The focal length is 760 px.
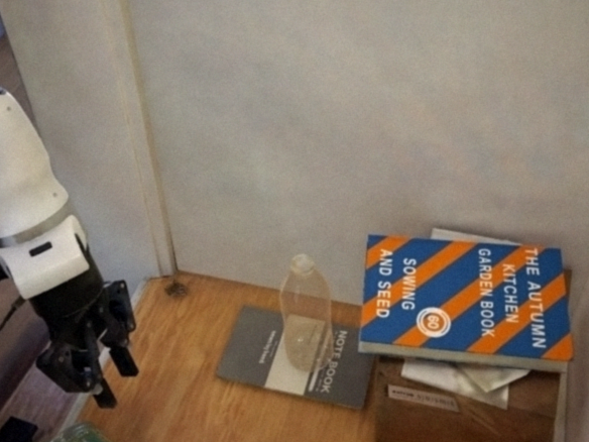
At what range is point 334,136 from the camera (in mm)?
939

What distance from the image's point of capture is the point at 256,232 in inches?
43.35

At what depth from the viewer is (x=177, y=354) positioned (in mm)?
1100

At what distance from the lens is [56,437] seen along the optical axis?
35.22 inches

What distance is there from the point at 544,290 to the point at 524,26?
0.999ft

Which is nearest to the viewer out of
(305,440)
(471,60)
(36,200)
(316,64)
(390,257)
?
(36,200)

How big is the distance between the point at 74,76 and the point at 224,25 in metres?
0.216

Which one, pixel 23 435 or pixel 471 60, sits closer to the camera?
pixel 471 60

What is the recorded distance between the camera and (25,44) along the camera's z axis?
93.5cm

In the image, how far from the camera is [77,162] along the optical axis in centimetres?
106.5

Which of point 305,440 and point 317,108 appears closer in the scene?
point 317,108

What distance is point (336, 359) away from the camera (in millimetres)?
1082

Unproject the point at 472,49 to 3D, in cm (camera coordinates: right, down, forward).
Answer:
(18.8, -18.1, 80.7)

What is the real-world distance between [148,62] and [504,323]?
52.3 cm

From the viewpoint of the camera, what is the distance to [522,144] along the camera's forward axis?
2.872 feet

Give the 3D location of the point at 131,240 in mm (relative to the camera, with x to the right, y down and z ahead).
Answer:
(-248, 30, 1157)

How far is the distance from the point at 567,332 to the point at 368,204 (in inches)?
11.62
